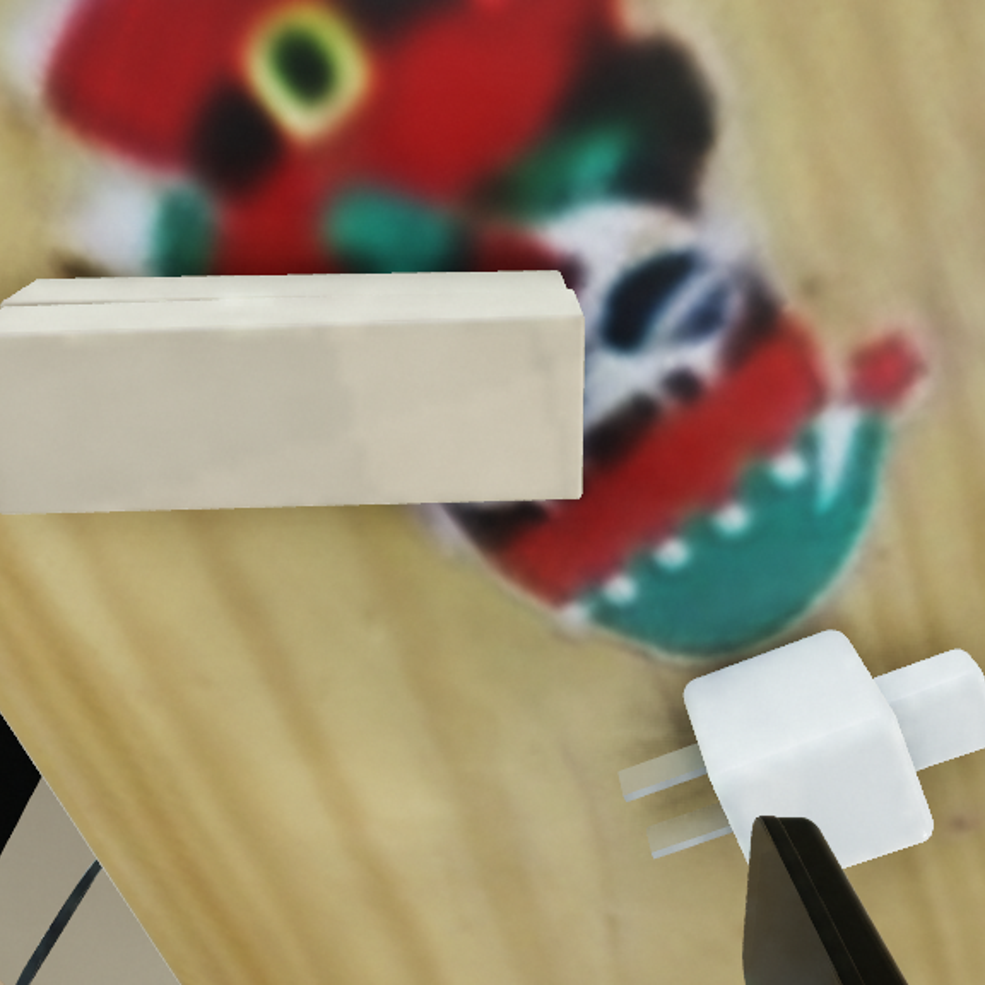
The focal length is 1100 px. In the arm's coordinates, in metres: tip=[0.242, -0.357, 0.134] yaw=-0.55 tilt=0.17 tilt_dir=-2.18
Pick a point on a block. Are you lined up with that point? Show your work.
Block: at (142, 368)
Going straight down, the gripper lands at: (389, 627)
Gap right in the image ≈ -0.028 m
Gap up in the image ≈ 0.053 m
Image right, in the arm's axes = (cos(yaw), sin(yaw)) = (cos(-0.55), sin(-0.55)) = (0.853, -0.523)
Image up, in the arm's axes = (-sin(yaw), cos(yaw)) = (0.523, 0.853)
Move = gap right × image right + gap up × image up = -0.028 × (0.853, -0.523) + 0.053 × (0.523, 0.853) = (0.004, 0.060) m
Target = tip + move = (0.242, -0.357) + (0.004, 0.060) = (0.246, -0.297) m
Distance to move = √(0.004² + 0.060²) = 0.060 m
Lined up (within 0.02 m)? 0.060 ≥ 0.02, so no
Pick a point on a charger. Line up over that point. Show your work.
Charger: at (809, 707)
Going straight down, the gripper lands at: (389, 627)
Gap right in the image ≈ 0.063 m
Gap up in the image ≈ -0.001 m
Image right, in the arm's axes = (cos(yaw), sin(yaw)) = (cos(-0.55), sin(-0.55)) = (0.853, -0.523)
Image up, in the arm's axes = (-sin(yaw), cos(yaw)) = (0.523, 0.853)
Move = gap right × image right + gap up × image up = 0.063 × (0.853, -0.523) + (-0.001) × (0.523, 0.853) = (0.053, -0.034) m
Target = tip + move = (0.242, -0.357) + (0.053, -0.034) = (0.295, -0.391) m
Distance to move = √(0.053² + (-0.034)²) = 0.063 m
Already lined up (within 0.02 m)? 0.063 ≥ 0.02, so no
